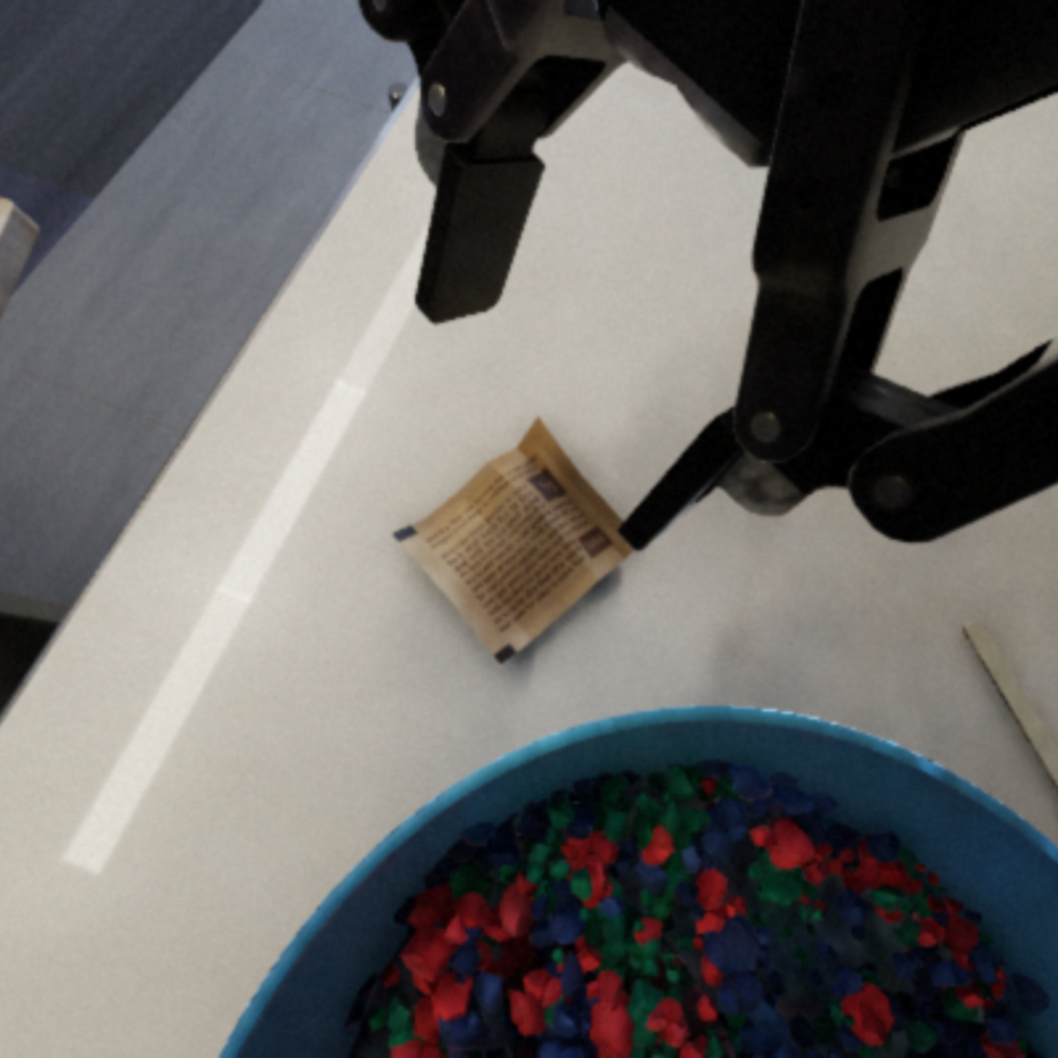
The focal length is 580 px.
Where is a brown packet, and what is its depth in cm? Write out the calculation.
Pixel: (540, 511)
Edges: (449, 598), (589, 484)
Apparent size = √((589 − 449)² + (598 − 484)²) = 181 px
Real size ≈ 5.5 cm
Distance = focal length × real size ÷ apparent size = 580 × 5.5 ÷ 181 = 17.6 cm
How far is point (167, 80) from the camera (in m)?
1.40
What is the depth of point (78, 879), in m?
0.15
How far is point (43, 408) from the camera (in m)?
1.13
